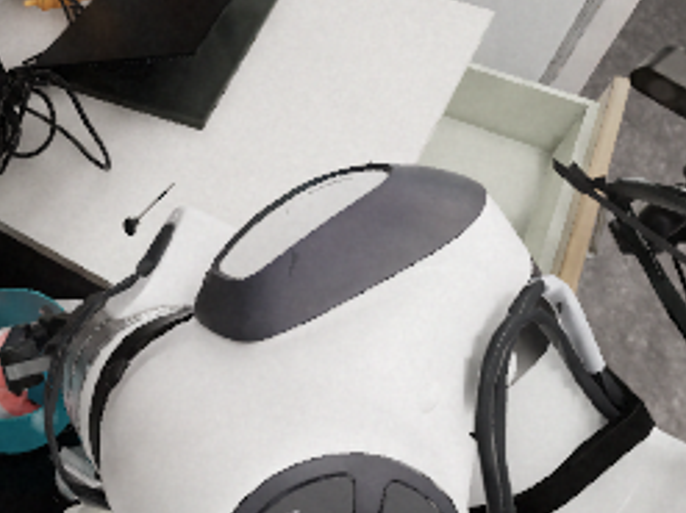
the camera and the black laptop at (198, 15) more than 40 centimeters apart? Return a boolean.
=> true
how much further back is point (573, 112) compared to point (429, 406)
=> Roughly 87.9 centimeters farther from the camera.
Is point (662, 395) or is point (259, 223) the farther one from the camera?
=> Point (662, 395) is further.
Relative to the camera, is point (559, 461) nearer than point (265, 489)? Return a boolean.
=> false
